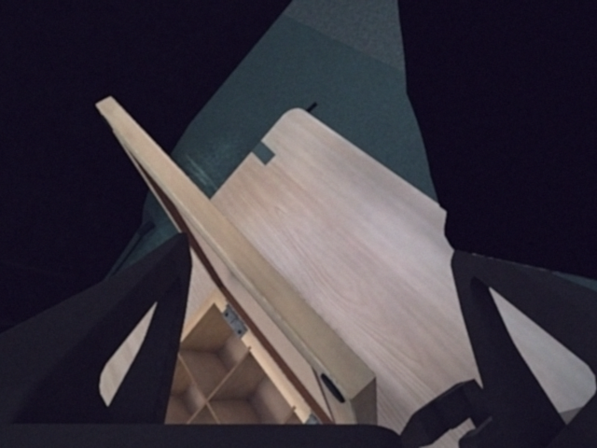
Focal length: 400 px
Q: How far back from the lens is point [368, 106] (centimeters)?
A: Approx. 128.2 cm
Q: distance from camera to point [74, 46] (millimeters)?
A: Approx. 1254 mm
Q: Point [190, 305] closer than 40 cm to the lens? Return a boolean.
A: False
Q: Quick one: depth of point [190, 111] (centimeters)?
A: Approx. 165.7 cm
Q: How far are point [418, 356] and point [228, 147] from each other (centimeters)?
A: Approx. 128.8 cm
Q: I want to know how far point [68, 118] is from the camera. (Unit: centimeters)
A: Approx. 132.1 cm
